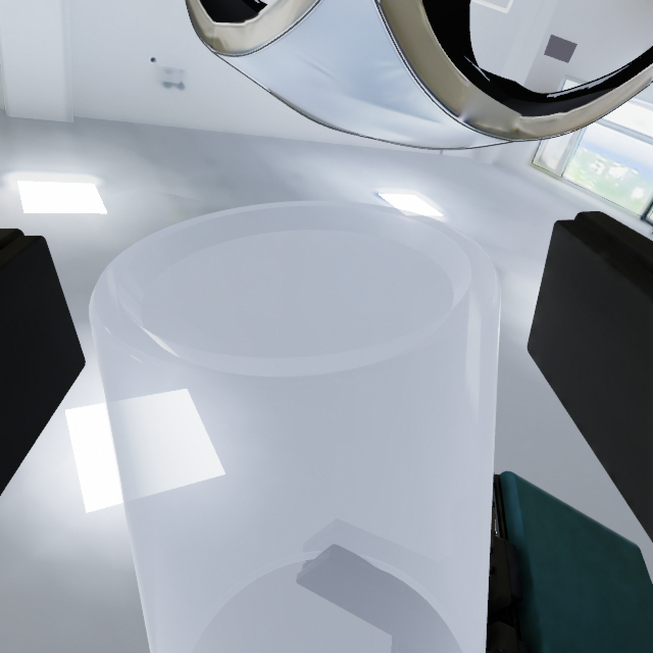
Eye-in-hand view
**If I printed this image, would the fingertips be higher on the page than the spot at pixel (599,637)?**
Yes.

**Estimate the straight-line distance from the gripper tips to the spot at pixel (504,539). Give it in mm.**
Distance from the fingertips to the spot at pixel (504,539): 183mm.

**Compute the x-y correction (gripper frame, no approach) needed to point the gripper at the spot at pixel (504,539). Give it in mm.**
It's 80mm to the right and 151mm down.

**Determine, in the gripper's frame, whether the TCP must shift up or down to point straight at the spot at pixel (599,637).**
You'd move down.

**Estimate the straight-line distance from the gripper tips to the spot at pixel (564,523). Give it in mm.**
Distance from the fingertips to the spot at pixel (564,523): 216mm.

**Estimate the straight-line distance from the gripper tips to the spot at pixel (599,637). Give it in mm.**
Distance from the fingertips to the spot at pixel (599,637): 207mm.

